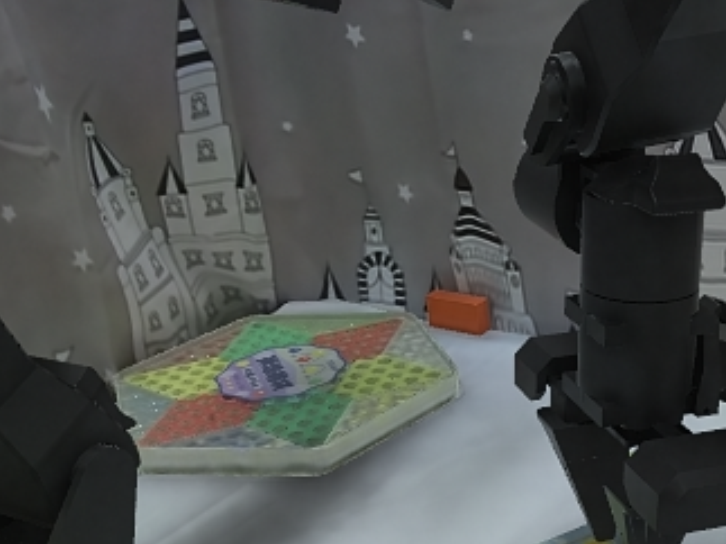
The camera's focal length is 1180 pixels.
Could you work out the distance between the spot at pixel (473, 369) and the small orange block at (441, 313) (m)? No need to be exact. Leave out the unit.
0.09
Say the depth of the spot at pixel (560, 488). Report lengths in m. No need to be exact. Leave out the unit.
0.75
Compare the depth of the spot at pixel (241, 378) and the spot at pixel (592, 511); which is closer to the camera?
spot at pixel (592, 511)
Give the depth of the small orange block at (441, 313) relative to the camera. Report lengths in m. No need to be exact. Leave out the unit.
1.02
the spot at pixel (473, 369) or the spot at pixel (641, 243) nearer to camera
spot at pixel (641, 243)
